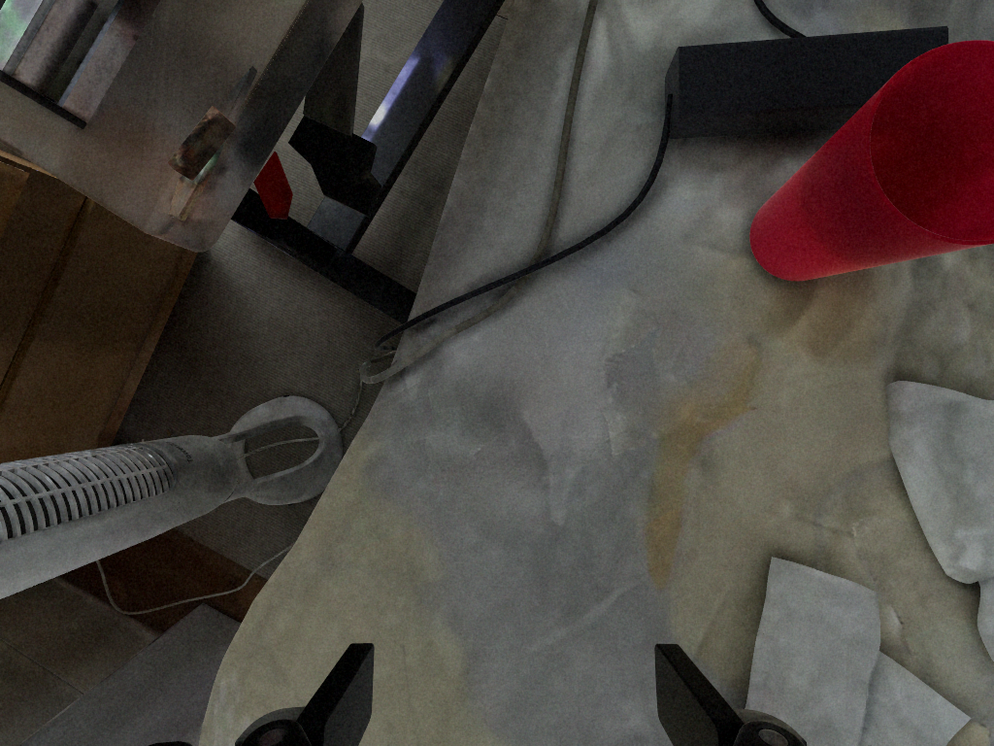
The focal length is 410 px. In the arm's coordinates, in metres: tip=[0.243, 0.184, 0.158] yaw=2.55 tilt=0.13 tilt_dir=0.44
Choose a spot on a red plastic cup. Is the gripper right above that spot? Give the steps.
Red plastic cup: pixel (857, 218)
Going straight down, the gripper lands at: (518, 519)
Gap right in the picture ≈ 0.142 m
Gap up in the picture ≈ 0.159 m
Picture right, in the arm's axes = (cos(yaw), sin(yaw)) = (cos(2.55), sin(2.55)) = (-0.830, 0.558)
Picture up, in the arm's axes = (-sin(yaw), cos(yaw)) = (-0.558, -0.830)
Move = gap right × picture right + gap up × picture up = 0.142 × (-0.830, 0.558) + 0.159 × (-0.558, -0.830) = (-0.207, -0.053) m
Target = tip + move = (0.243, 0.184) + (-0.207, -0.053) = (0.036, 0.131) m
Distance to move = √((-0.207)² + (-0.053)²) = 0.214 m
Lined up (within 0.02 m)? 0.214 ≥ 0.02, so no
